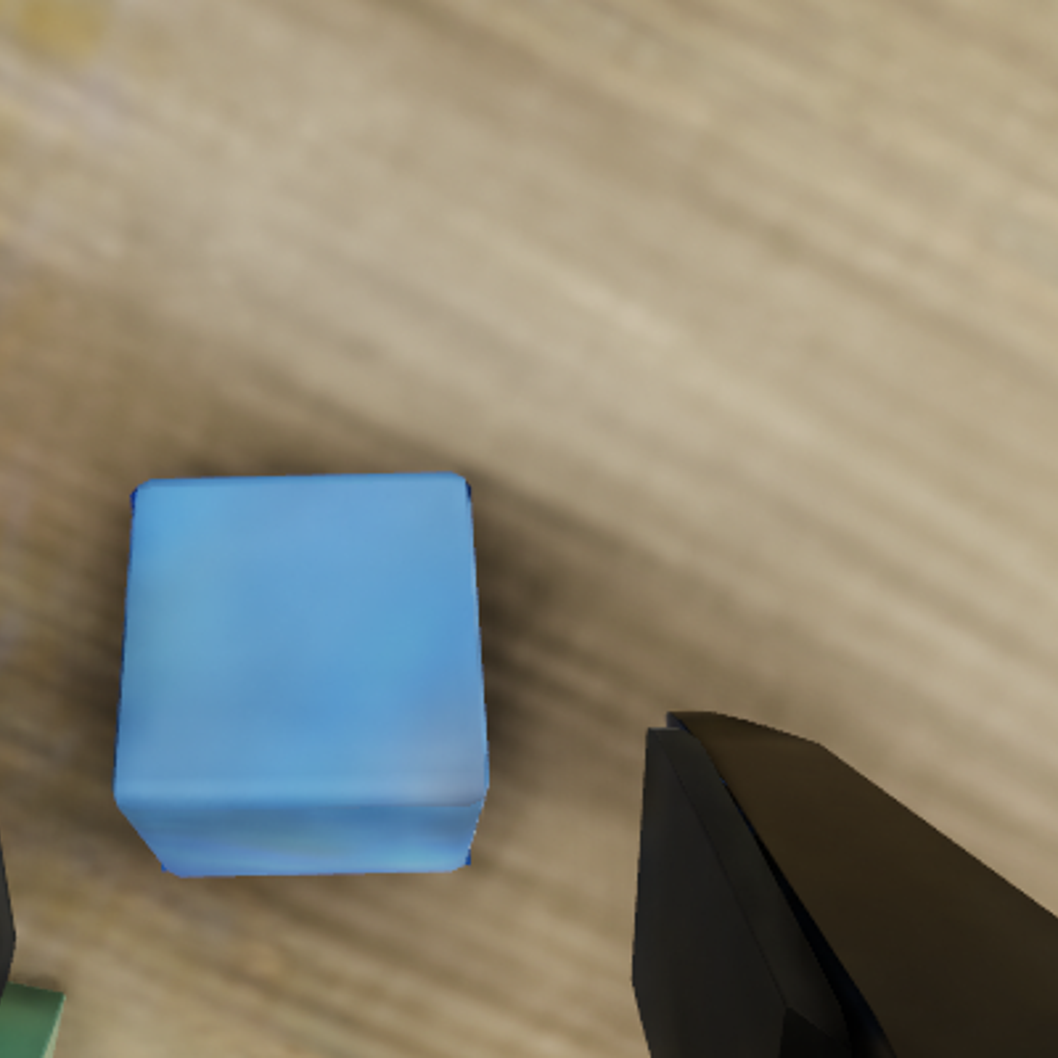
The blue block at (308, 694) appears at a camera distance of 9.8 centimetres.
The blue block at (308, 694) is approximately 3.0 centimetres in width.
